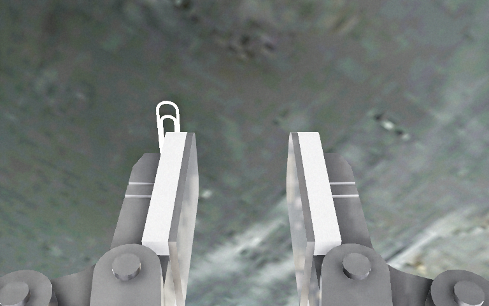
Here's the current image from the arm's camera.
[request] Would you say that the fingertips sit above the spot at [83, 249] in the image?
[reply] Yes.
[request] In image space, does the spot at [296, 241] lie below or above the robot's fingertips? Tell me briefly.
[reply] In the image, the spot at [296, 241] is below the robot's fingertips.
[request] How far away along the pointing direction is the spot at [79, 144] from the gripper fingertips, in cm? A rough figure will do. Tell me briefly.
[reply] 5 cm from the fingertips.
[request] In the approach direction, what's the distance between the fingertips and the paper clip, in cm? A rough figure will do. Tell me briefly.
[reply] Something like 5 cm.
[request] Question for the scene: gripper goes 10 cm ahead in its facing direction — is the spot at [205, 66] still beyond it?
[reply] No.
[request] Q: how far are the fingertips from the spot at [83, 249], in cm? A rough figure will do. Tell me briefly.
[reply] Close to 13 cm.
